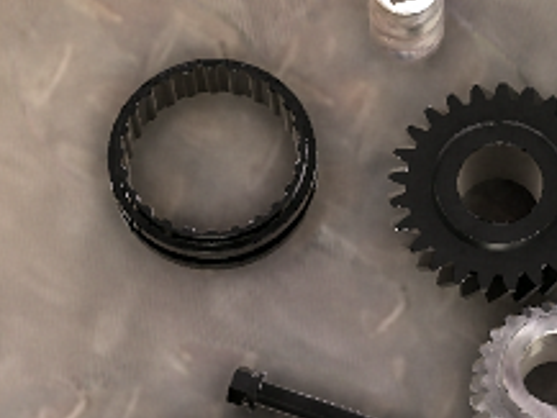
The estimated distance from the dark synchro sleeve at pixel (175, 244) to the large black helical gear at pixel (455, 239) is 8.8 centimetres.
The dark synchro sleeve at pixel (175, 244) is at a depth of 106.1 centimetres.
The straight-line distance between the surface at (465, 26) and the surface at (255, 393) is 14.6 centimetres.
